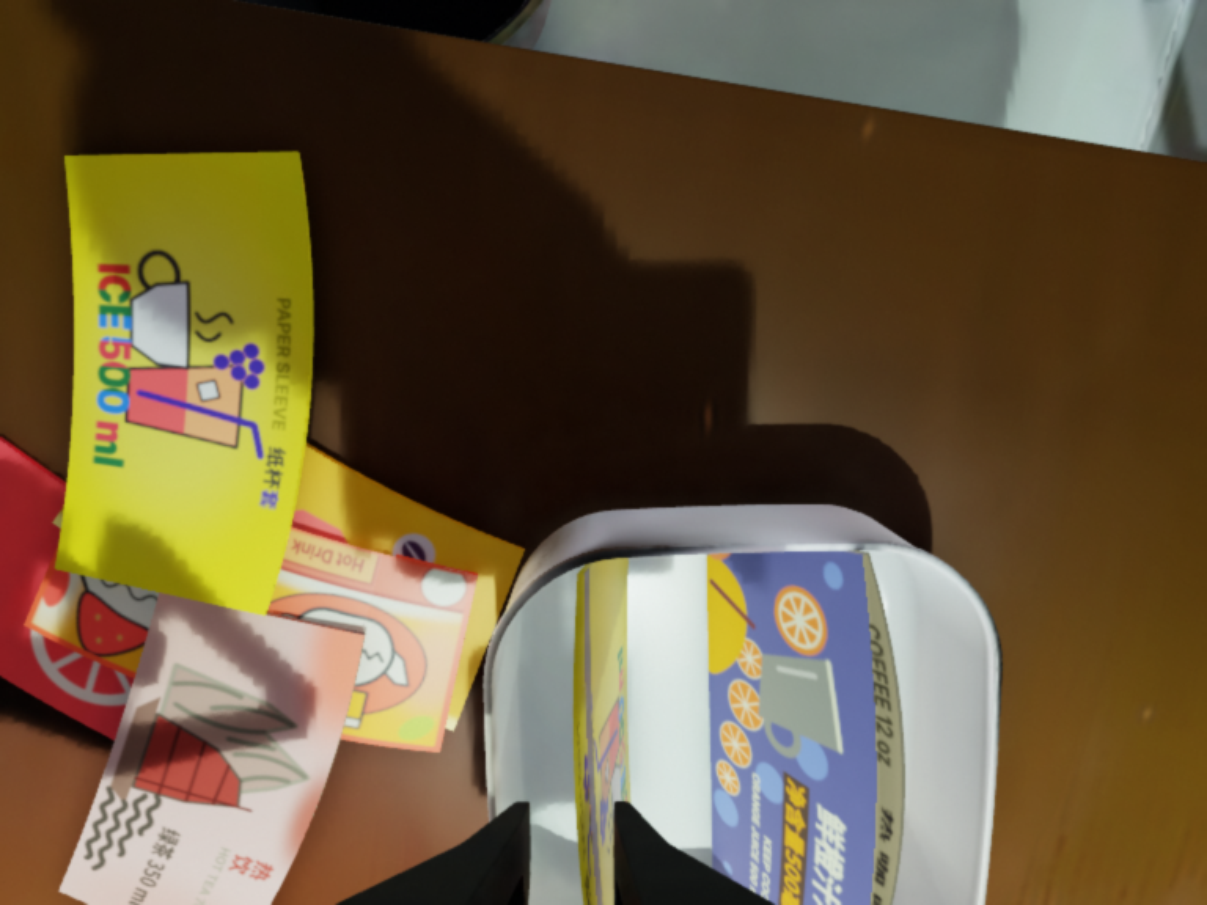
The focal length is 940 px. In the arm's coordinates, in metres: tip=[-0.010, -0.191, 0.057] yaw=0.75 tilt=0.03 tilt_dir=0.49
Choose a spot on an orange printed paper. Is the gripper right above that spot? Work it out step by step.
Orange printed paper: pixel (407, 662)
Where the gripper would land: (572, 641)
Error right in the image ≈ -0.047 m
Error up in the image ≈ -0.004 m
Image right, in the arm's axes = (cos(yaw), sin(yaw)) = (cos(0.75), sin(0.75)) = (0.732, 0.682)
Image up, in the arm's axes = (-sin(yaw), cos(yaw)) = (-0.682, 0.732)
Move = error right × image right + error up × image up = -0.047 × (0.732, 0.682) + (-0.004) × (-0.682, 0.732) = (-0.032, -0.035) m
Target = tip + move = (-0.010, -0.191) + (-0.032, -0.035) = (-0.042, -0.226) m
Length of the move = √((-0.032)² + (-0.035)²) = 0.047 m
Lined up (within 0.02 m)? 0.047 ≥ 0.02, so no
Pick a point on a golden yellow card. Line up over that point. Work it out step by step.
Golden yellow card: pixel (349, 520)
Where the gripper would land: (572, 641)
Error right in the image ≈ -0.061 m
Error up in the image ≈ 0.037 m
Image right, in the arm's axes = (cos(yaw), sin(yaw)) = (cos(0.75), sin(0.75)) = (0.732, 0.682)
Image up, in the arm's axes = (-sin(yaw), cos(yaw)) = (-0.682, 0.732)
Move = error right × image right + error up × image up = -0.061 × (0.732, 0.682) + 0.037 × (-0.682, 0.732) = (-0.070, -0.015) m
Target = tip + move = (-0.010, -0.191) + (-0.070, -0.015) = (-0.080, -0.206) m
Length of the move = √((-0.070)² + (-0.015)²) = 0.072 m
Lined up before the move (within 0.02 m)? 0.072 ≥ 0.02, so no
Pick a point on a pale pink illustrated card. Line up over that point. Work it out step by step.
Pale pink illustrated card: pixel (162, 820)
Where the gripper would land: (572, 641)
Error right in the image ≈ -0.118 m
Error up in the image ≈ -0.052 m
Image right, in the arm's axes = (cos(yaw), sin(yaw)) = (cos(0.75), sin(0.75)) = (0.732, 0.682)
Image up, in the arm's axes = (-sin(yaw), cos(yaw)) = (-0.682, 0.732)
Move = error right × image right + error up × image up = -0.118 × (0.732, 0.682) + (-0.052) × (-0.682, 0.732) = (-0.051, -0.119) m
Target = tip + move = (-0.010, -0.191) + (-0.051, -0.119) = (-0.061, -0.310) m
Length of the move = √((-0.051)² + (-0.119)²) = 0.129 m
Lined up before the move (within 0.02 m)? 0.129 ≥ 0.02, so no
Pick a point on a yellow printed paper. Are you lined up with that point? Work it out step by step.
Yellow printed paper: pixel (146, 370)
Where the gripper would land: (572, 641)
Error right in the image ≈ -0.110 m
Error up in the image ≈ 0.078 m
Image right, in the arm's axes = (cos(yaw), sin(yaw)) = (cos(0.75), sin(0.75)) = (0.732, 0.682)
Image up, in the arm's axes = (-sin(yaw), cos(yaw)) = (-0.682, 0.732)
Move = error right × image right + error up × image up = -0.110 × (0.732, 0.682) + 0.078 × (-0.682, 0.732) = (-0.134, -0.018) m
Target = tip + move = (-0.010, -0.191) + (-0.134, -0.018) = (-0.144, -0.209) m
Length of the move = √((-0.134)² + (-0.018)²) = 0.135 m
Lined up (within 0.02 m)? 0.135 ≥ 0.02, so no
